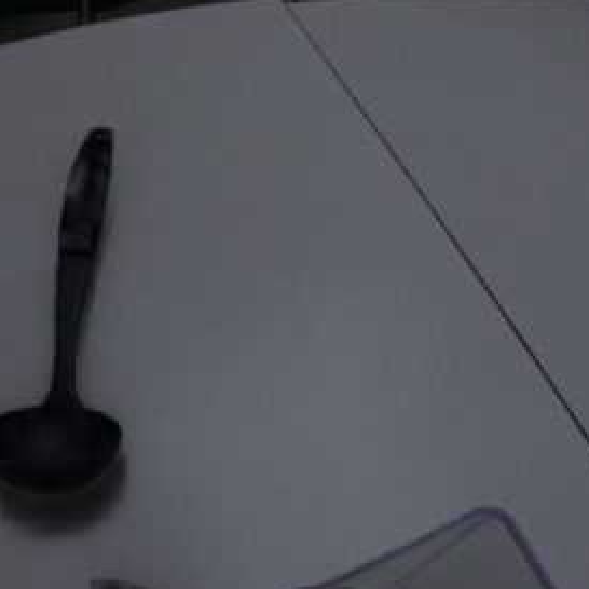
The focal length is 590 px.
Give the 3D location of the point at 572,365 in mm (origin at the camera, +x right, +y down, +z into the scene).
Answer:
(218, 59, 423)

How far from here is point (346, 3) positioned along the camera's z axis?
0.714m

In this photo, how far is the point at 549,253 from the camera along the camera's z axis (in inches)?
19.23

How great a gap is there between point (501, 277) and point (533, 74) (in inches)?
13.96

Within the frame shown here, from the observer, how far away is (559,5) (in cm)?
80.9

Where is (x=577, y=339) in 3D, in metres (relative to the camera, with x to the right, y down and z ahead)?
(0.229, 0.039, 0.437)

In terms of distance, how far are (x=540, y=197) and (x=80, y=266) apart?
1.380 ft

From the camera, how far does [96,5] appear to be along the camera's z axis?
1066 mm

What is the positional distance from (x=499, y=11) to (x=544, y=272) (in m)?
0.498

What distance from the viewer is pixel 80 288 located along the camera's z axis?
40.3 cm

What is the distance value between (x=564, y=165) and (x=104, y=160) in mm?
456

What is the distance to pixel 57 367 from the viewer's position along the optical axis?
37.7 cm

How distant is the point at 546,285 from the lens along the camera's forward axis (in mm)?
467

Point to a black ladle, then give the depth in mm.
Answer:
[63,430], 367 mm

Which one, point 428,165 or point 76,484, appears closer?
point 76,484

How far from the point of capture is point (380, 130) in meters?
0.563
